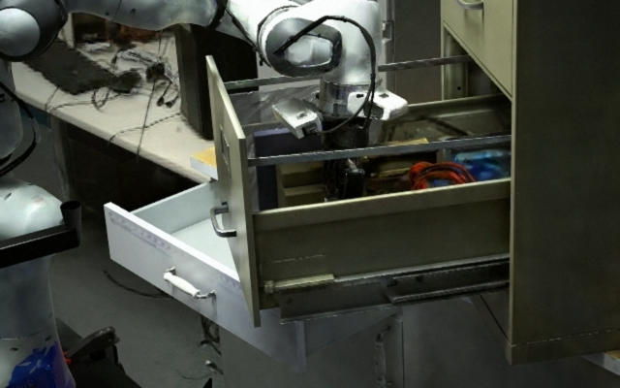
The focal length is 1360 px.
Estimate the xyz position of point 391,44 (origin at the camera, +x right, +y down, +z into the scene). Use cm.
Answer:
(15.4, -28.1, 254.7)

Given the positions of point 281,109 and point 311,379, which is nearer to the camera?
point 281,109

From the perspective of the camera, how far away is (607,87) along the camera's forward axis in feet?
6.295

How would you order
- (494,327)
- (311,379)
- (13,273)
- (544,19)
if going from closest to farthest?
(544,19) < (13,273) < (494,327) < (311,379)

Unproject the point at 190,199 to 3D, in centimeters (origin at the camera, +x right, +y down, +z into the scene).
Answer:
(-25.2, 1.1, 285.7)

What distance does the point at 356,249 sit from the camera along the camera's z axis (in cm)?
198.7

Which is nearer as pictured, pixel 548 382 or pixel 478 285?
pixel 478 285

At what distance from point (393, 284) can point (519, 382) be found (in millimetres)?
439

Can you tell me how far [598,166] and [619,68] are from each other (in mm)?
150

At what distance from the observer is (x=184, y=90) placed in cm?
346.1

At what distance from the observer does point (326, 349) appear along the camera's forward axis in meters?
2.757

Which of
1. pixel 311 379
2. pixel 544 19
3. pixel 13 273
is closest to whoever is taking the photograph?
pixel 544 19

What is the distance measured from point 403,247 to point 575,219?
258mm

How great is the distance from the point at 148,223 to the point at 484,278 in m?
0.862

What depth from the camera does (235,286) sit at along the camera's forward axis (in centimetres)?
245.7

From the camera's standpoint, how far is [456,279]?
6.647ft

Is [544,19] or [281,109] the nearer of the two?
[544,19]

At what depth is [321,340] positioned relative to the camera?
2418 millimetres

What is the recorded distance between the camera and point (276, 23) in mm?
1936

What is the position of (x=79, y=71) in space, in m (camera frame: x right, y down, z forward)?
(-0.652, -0.347, 3.844)

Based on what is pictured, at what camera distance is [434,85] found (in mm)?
2669

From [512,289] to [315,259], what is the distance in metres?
0.304

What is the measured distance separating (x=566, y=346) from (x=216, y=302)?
718 millimetres
